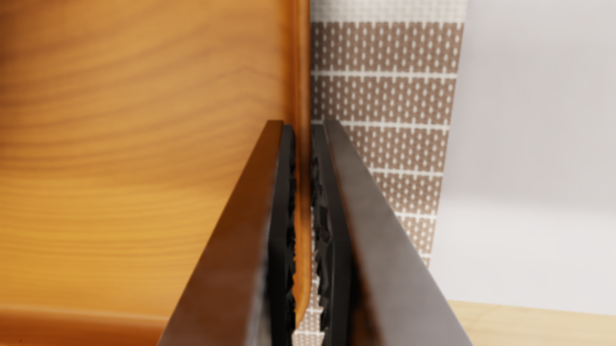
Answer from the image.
**Question:** Where along the depth axis is the surface at column 38, row 282, counting from the camera?
**Answer:** Roughly 12.5 centimeters.

**Question:** What's the camera depth reading for the surface at column 292, row 205?
**Answer:** Roughly 5.4 centimeters.

**Question:** Work out which of the surface at column 274, row 248 and the surface at column 167, row 68 is closer to the camera.
**Answer:** The surface at column 274, row 248.

**Question:** need distance the surface at column 50, row 292 to the surface at column 425, row 156
**Answer:** Roughly 13.3 centimeters.

